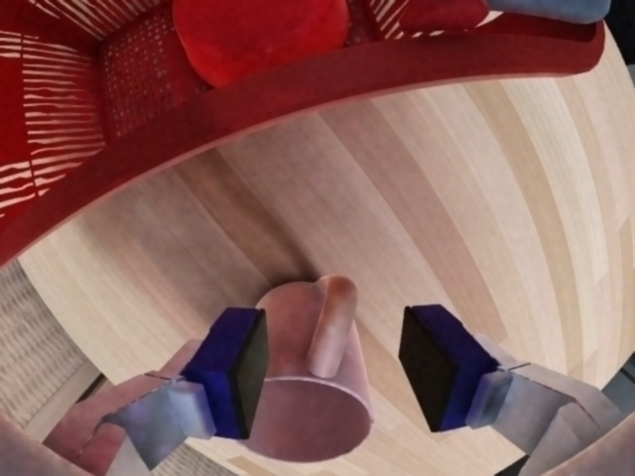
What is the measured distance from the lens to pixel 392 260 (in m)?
0.199

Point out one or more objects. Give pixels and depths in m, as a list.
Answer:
- red basket (457,52): 0.037 m

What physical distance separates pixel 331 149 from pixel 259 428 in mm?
186

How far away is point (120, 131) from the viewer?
0.555 ft

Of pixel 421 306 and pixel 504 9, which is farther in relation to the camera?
pixel 421 306

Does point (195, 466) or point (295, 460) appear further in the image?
point (195, 466)

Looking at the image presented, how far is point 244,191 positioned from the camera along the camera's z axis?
18.6 cm

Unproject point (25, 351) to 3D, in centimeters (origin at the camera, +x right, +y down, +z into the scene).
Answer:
(-34.4, 13.4, 17.4)

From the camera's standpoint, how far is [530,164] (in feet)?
0.586

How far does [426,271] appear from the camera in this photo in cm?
20.2

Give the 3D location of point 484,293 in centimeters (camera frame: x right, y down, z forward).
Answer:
(14.6, 4.8, 20.8)

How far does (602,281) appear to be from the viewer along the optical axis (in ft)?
0.692

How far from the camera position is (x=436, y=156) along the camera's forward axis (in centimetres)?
17.9

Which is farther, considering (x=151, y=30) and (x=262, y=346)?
(x=151, y=30)

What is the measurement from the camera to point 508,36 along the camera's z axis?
0.117ft

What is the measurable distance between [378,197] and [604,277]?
32.6 cm

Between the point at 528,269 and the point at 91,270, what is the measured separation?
410 millimetres

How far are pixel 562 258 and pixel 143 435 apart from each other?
1.062 feet
